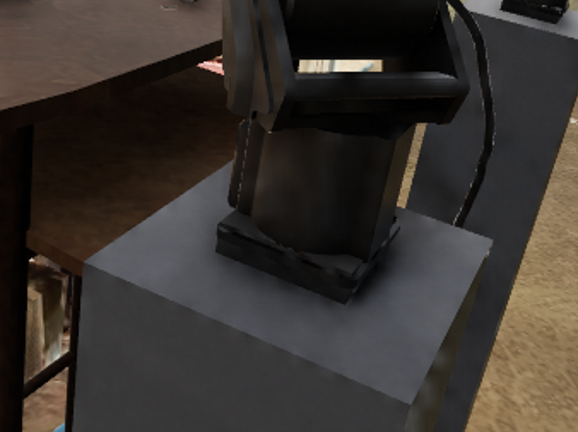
the spot at (x=281, y=345) camera range (m): 0.30
relative depth the spot at (x=135, y=128) wrt the spot at (x=91, y=245) (m): 0.17
range to the black power cord located at (x=486, y=82) (m): 0.58
the spot at (x=565, y=65) vs the spot at (x=89, y=193) closest: spot at (x=89, y=193)
the spot at (x=122, y=393) depth (m): 0.35
the spot at (x=503, y=19) depth from viewpoint (m): 0.82
